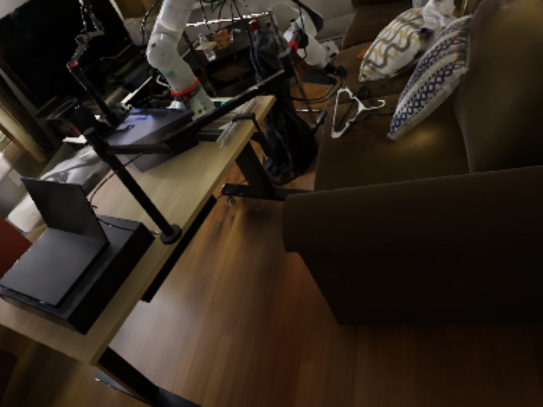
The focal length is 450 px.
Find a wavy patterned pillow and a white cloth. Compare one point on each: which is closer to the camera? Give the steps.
Wavy patterned pillow: at (381, 59), depth ≈ 217.2 cm
White cloth: at (440, 9), depth ≈ 190.5 cm
Depths: 190.5 < 217.2
Closer: white cloth
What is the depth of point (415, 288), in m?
1.63
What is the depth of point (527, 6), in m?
1.56
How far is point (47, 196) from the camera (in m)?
1.52
